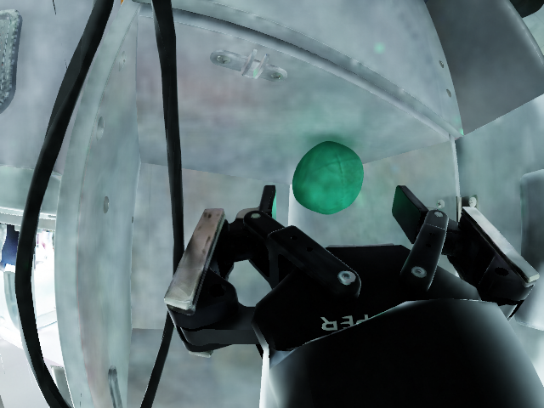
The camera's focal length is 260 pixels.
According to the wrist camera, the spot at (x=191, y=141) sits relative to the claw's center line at 14 mm up.
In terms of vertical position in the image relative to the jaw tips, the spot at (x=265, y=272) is further down.
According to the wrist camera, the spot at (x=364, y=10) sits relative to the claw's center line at 124 mm up.
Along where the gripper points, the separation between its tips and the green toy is 29 mm.
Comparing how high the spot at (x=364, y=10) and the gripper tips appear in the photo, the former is higher.
